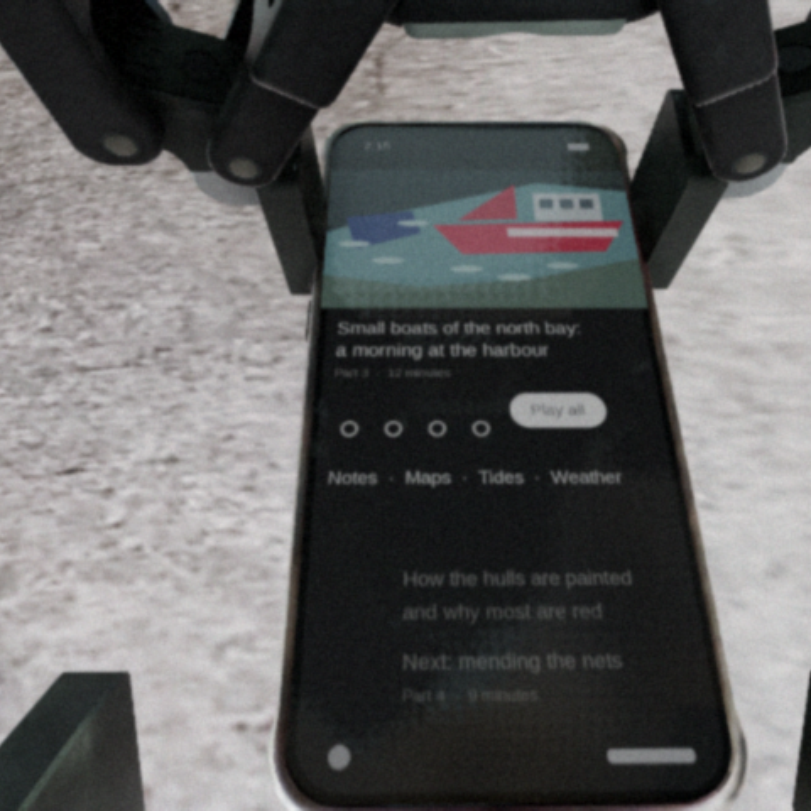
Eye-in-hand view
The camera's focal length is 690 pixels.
the black smartphone @ <489, 463> up/down from approach axis (gripper frame) = Up 22 mm.
the spot at pixel <343, 171> L/R of the gripper = Left.
the spot at pixel <149, 168> separation from fingertips = 261 mm.
the black smartphone @ <489, 463> approach depth from fingertips = 30 mm.
the black smartphone @ <489, 463> left/right from fingers = Right 6 mm.
the spot at pixel <343, 171> along-axis distance ahead of gripper = 78 mm.
